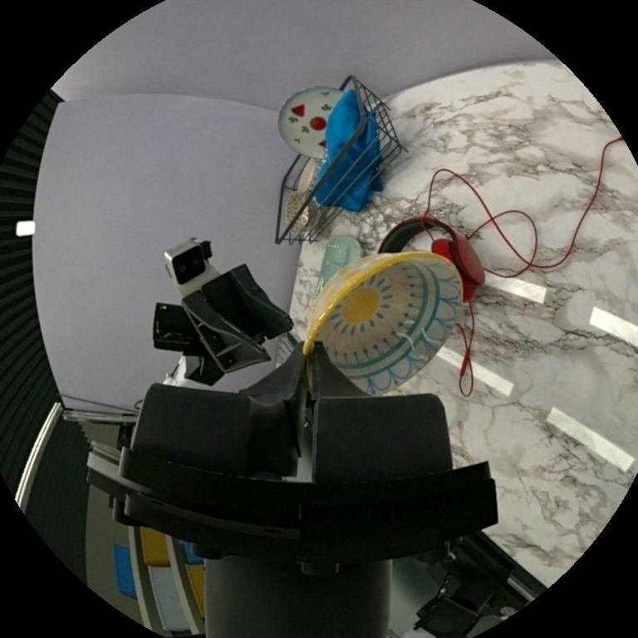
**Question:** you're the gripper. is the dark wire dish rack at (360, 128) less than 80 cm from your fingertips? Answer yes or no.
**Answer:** Yes.

